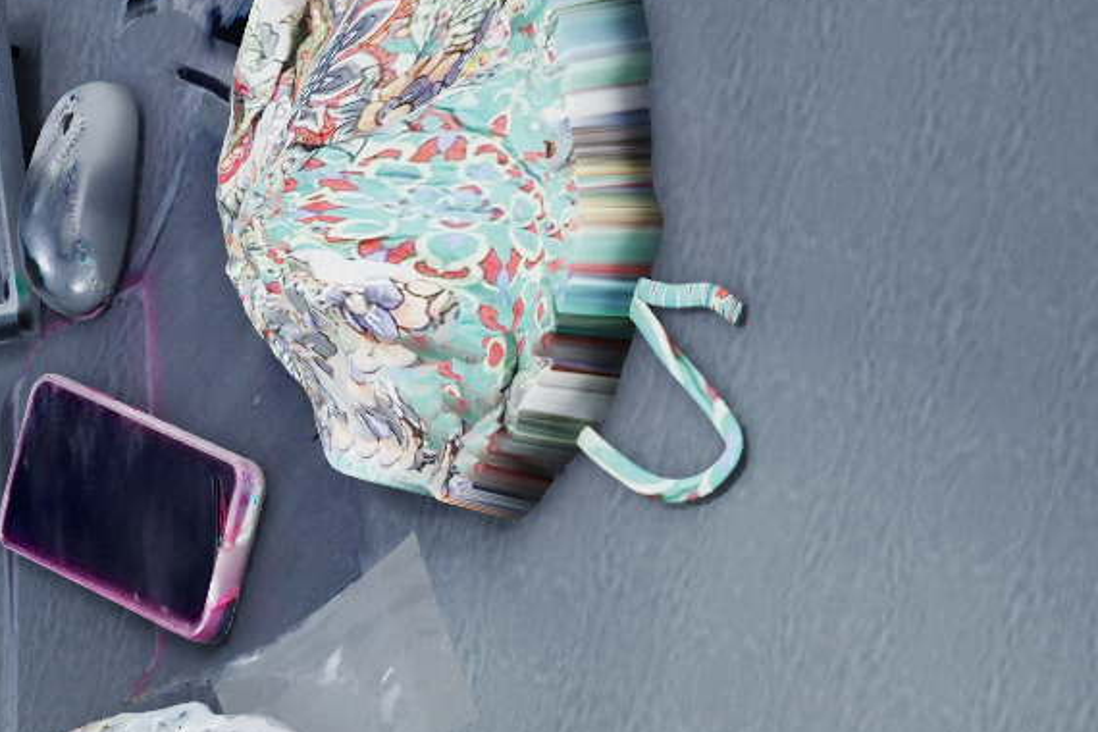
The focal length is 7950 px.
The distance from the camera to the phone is 3.52 m.
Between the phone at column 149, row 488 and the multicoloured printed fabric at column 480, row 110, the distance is 0.29 m.
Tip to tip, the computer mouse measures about 0.11 m.
